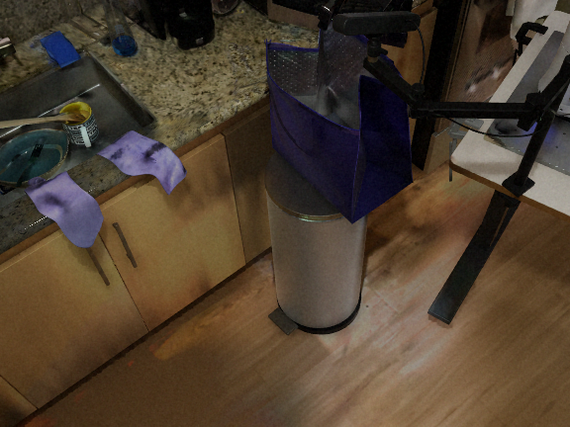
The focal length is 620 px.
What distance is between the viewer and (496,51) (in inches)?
83.80

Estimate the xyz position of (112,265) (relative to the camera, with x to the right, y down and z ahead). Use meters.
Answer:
(-0.467, 0.140, 1.654)

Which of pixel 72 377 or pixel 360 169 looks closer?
pixel 360 169

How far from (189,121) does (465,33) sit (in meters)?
0.944

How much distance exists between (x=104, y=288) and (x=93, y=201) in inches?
15.58

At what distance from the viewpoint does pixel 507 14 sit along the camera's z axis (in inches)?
77.20

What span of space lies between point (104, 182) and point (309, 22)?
68.7 cm

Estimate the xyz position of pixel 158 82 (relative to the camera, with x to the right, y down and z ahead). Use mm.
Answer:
(-327, -339, 1585)

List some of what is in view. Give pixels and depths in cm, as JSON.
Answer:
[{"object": "transparent bottle", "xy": [116, 24], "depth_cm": 157.7}, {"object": "trash can", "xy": [304, 231], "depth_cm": 163.6}, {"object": "teal bowl", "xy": [5, 156], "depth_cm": 158.9}, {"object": "cabinet door", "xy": [65, 308], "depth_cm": 164.2}, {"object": "light purple cloth", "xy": [151, 161], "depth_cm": 143.7}]

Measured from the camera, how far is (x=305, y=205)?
159.2 centimetres

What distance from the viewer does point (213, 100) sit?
1539 millimetres

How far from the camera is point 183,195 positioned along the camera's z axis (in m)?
1.661

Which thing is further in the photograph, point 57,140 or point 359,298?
point 359,298

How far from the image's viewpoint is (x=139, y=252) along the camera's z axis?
1.695 meters

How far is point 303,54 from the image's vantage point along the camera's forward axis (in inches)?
57.08

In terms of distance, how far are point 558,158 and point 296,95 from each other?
2.103 feet

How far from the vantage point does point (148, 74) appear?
160.5cm

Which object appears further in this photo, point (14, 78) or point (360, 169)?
point (14, 78)
